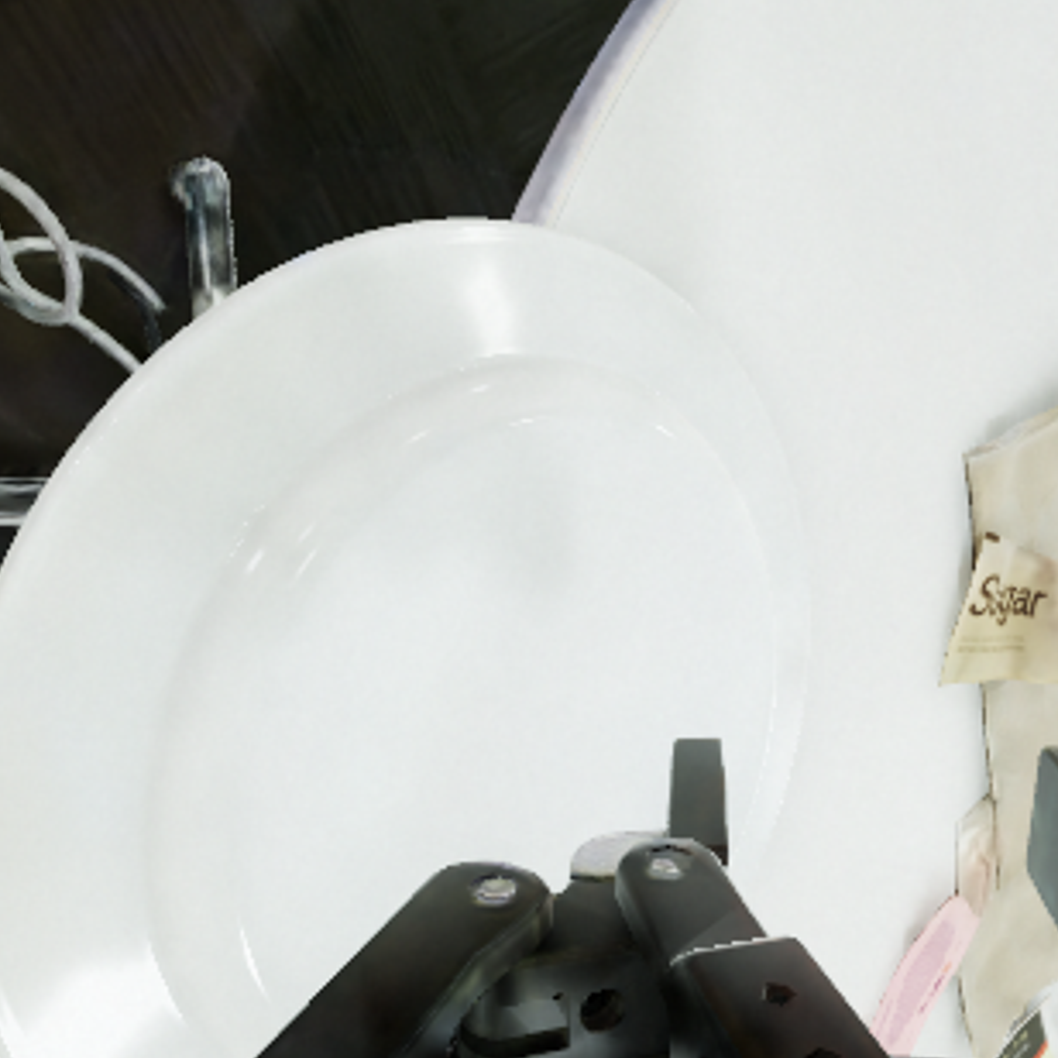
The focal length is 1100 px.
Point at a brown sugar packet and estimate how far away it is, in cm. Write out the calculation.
Position in the image: (1008, 585)
Opposite edges: (1013, 543), (1013, 680)
Size in pixels = 680 - 543 = 137 px
Physical size ≈ 4.4 cm
Depth = focal length × physical size / size in pixels = 1100 × 4.4 / 137 = 35.3 cm
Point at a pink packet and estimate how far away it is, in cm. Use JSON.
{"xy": [922, 956], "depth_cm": 36.1}
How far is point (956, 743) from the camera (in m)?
0.360
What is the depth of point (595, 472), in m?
0.196
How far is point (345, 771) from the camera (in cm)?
16.9
